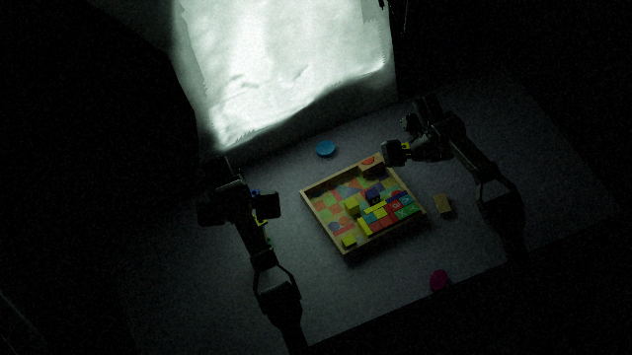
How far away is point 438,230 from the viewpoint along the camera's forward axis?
2.59 meters

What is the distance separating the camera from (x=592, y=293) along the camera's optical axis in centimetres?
285.3

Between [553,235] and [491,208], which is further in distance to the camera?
[553,235]

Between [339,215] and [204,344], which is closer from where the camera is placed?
[204,344]

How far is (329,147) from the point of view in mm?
2786

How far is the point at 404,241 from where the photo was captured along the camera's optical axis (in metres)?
2.58

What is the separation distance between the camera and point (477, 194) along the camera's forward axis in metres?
2.22

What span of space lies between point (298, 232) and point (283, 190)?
142mm

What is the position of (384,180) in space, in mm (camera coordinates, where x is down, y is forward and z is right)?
(9, 2702, 175)

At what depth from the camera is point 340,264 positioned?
2562 mm

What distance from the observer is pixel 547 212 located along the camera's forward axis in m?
2.58

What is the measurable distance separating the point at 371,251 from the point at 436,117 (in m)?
0.39

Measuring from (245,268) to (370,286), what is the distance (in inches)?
12.37

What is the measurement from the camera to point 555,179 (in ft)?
8.67

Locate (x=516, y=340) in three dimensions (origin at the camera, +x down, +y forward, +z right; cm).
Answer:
(36.5, 237.2, 44.9)

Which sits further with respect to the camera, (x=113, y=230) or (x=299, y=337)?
(x=113, y=230)

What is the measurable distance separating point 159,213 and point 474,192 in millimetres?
805
